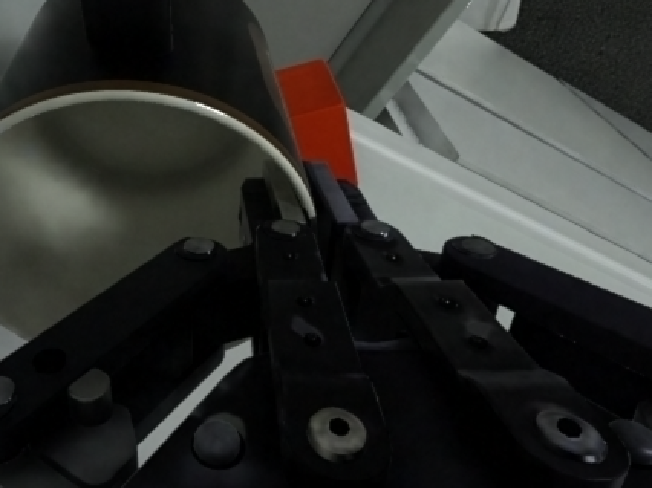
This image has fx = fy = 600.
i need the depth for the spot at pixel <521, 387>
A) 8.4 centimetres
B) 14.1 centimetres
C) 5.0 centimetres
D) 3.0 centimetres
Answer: A)
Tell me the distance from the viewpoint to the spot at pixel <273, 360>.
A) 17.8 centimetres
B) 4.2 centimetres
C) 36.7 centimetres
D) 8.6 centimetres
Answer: D)
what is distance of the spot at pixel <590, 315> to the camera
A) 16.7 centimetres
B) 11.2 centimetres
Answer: B)
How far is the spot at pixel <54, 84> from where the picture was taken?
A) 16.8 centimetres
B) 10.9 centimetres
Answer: B)
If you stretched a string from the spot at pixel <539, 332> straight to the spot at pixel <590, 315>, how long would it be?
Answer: 1.6 centimetres.
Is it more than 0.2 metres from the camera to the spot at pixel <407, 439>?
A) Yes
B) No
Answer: B)
